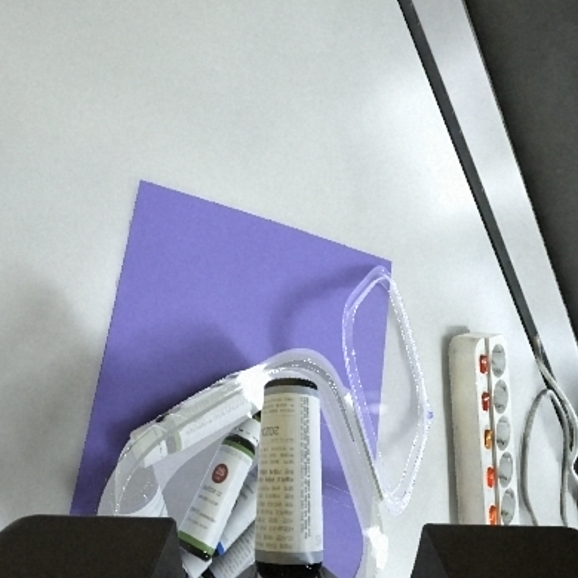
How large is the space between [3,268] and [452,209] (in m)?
0.46

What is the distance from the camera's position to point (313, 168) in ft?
1.08

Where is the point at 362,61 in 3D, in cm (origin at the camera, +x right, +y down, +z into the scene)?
(7.6, -23.5, 37.1)

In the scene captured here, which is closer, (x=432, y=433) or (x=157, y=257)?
(x=157, y=257)

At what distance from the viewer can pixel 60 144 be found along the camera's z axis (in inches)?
8.19

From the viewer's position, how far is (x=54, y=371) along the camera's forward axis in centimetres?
21.0

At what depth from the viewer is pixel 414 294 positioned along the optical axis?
420mm

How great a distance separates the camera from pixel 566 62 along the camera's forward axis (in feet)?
1.61

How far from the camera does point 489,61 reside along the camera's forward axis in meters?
0.54

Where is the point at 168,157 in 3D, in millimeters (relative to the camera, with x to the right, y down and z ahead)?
(-82, -89, 247)

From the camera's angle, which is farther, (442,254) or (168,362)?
(442,254)

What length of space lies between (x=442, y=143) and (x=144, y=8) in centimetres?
36.9

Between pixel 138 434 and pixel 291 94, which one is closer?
pixel 138 434

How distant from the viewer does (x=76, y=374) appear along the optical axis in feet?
0.71

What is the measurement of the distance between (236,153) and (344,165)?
12.0 cm

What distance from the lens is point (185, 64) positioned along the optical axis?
0.25 metres

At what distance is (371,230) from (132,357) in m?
0.25

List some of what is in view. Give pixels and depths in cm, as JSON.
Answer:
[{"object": "white power strip", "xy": [479, 351], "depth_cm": 43.8}, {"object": "power strip cable", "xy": [528, 427], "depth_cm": 58.5}, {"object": "olive banded bottle", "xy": [220, 486], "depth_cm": 23.6}]
